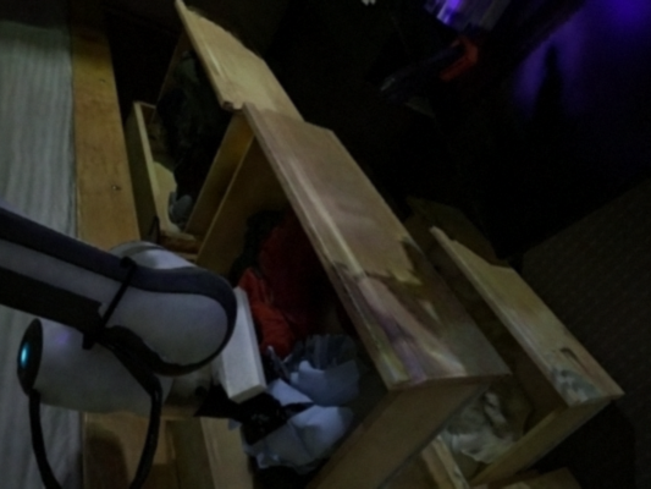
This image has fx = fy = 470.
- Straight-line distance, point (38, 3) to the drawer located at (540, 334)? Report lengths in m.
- 1.809m
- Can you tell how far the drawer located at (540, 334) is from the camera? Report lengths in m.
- 0.926m
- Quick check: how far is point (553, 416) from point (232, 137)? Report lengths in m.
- 0.845m
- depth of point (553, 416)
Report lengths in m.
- 0.853m
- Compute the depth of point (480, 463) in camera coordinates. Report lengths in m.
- 1.116m
